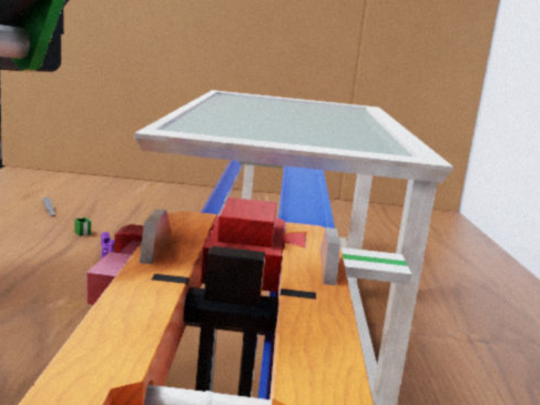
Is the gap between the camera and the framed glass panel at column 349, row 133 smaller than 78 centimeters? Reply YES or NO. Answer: YES
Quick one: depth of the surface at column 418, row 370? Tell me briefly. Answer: Approximately 50.1 centimeters.
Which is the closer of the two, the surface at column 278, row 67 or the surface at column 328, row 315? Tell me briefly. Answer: The surface at column 328, row 315 is closer.
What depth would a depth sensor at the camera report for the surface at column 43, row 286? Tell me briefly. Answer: It's roughly 57.7 centimeters from the lens.
